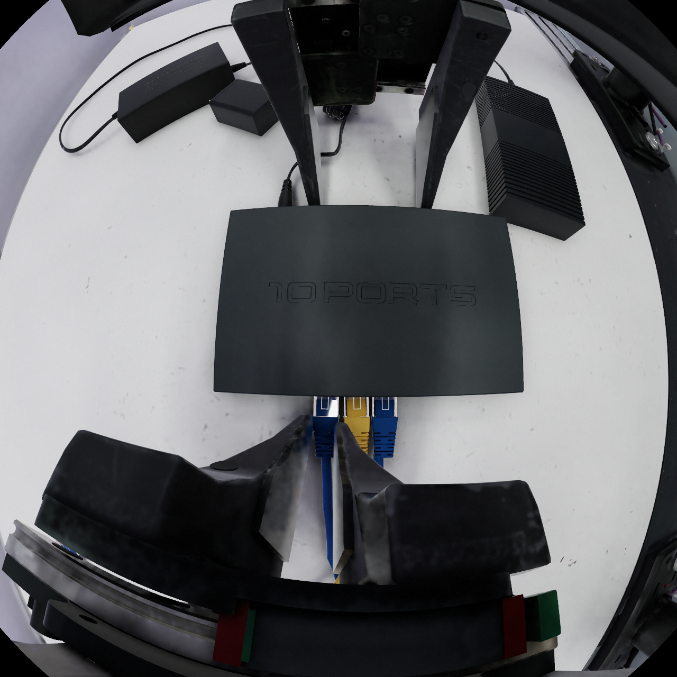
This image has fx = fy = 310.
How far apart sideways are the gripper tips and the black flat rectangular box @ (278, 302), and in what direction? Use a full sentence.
I need to move sideways to line up with the black flat rectangular box @ (278, 302), and the move is 2.4 centimeters to the left.
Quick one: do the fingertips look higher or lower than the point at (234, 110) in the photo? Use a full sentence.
The fingertips are lower in the photo.
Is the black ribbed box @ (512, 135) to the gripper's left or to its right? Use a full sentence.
The black ribbed box @ (512, 135) lies to the gripper's right.
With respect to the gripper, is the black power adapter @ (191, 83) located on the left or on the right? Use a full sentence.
Relative to the gripper, the black power adapter @ (191, 83) is on the left.
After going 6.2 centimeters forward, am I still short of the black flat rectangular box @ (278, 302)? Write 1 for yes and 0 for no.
0
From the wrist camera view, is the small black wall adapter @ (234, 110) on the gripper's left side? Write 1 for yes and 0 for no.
1
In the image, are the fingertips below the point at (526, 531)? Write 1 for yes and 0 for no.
0.
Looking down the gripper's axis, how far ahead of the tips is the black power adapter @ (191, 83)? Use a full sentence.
The along-axis distance from the fingertips to the black power adapter @ (191, 83) works out to 17.6 centimeters.
